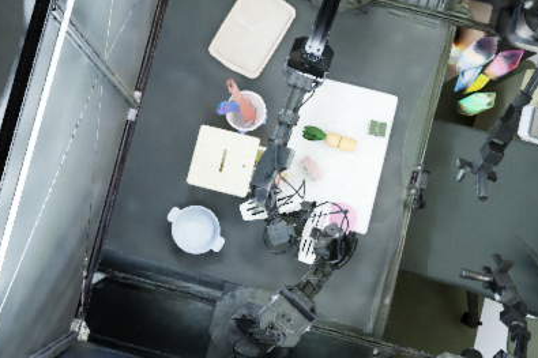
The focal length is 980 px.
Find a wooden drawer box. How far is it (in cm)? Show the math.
Location: (217, 151)
Opposite edges: (193, 153), (253, 168)
Size in pixels = sqrt((253 - 193)^2 + (168 - 153)^2) = 62 px
Physical size: about 15.2 cm
Distance from the camera = focal length * physical size / size in pixels = 980 * 15.2 / 62 = 240.3 cm
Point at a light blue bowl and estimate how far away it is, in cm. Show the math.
Location: (204, 228)
Opposite edges: (194, 205), (198, 253)
Size in pixels = sqrt((198 - 194)^2 + (253 - 205)^2) = 48 px
Physical size: about 12.1 cm
Distance from the camera = focal length * physical size / size in pixels = 980 * 12.1 / 48 = 247.0 cm
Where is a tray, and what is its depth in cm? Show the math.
Location: (254, 19)
Opposite edges: (227, 15), (276, 46)
Size in pixels = sqrt((276 - 227)^2 + (46 - 15)^2) = 58 px
Physical size: about 15.0 cm
Distance from the camera = focal length * physical size / size in pixels = 980 * 15.0 / 58 = 253.4 cm
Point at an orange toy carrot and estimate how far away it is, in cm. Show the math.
Location: (312, 132)
Opposite edges: (303, 130), (338, 141)
Size in pixels = sqrt((338 - 303)^2 + (141 - 130)^2) = 37 px
Physical size: about 9.5 cm
Distance from the camera = focal length * physical size / size in pixels = 980 * 9.5 / 37 = 251.6 cm
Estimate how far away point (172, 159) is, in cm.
253.7
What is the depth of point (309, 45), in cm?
223.7
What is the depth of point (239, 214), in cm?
251.4
